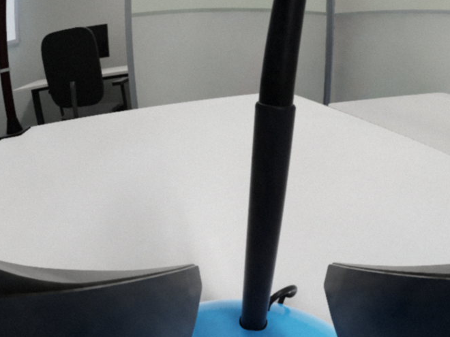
[request] Figure out the distance from the fingertips to point column 433, row 250. I need it in cm. Reply in plain English.
[reply] That's about 18.6 cm.
[request] On which side, left or right, of the fingers is point column 226, row 260? Reply in plain English.
[reply] Left, no doubt.
[request] Looking at the gripper, is point column 418, row 195 off to its left or its right? Reply in plain English.
[reply] Hmm, right.
